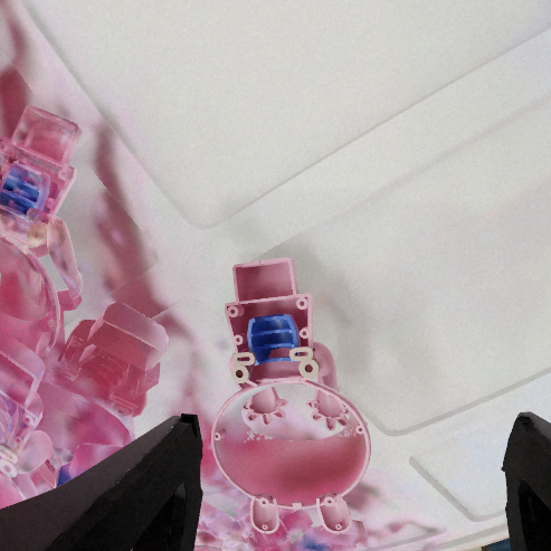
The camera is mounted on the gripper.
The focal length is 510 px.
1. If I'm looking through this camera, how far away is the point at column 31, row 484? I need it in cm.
16.0 centimeters.
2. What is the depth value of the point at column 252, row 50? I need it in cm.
14.8 centimeters.
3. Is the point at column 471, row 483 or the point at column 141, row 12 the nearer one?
The point at column 141, row 12.
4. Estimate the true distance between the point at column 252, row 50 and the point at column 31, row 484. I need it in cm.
16.7 centimeters.
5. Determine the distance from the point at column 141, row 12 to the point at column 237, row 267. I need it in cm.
9.6 centimeters.
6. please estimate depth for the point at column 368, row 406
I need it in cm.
23.1 centimeters.
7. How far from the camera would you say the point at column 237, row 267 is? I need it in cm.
18.7 centimeters.
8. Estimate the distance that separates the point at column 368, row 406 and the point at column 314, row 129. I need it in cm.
13.4 centimeters.
